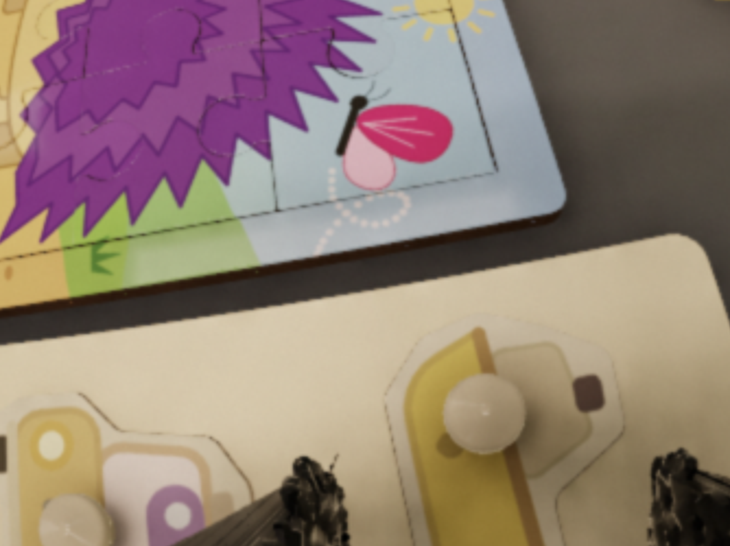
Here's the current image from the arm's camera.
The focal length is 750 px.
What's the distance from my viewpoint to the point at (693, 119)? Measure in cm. 14.2 centimetres
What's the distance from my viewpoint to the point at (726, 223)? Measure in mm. 133 millimetres
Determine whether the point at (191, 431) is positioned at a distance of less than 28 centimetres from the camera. yes
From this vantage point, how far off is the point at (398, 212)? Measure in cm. 13.4 centimetres
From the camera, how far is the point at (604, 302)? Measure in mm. 123 millimetres
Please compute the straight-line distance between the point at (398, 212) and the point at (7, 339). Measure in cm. 8.1 centimetres
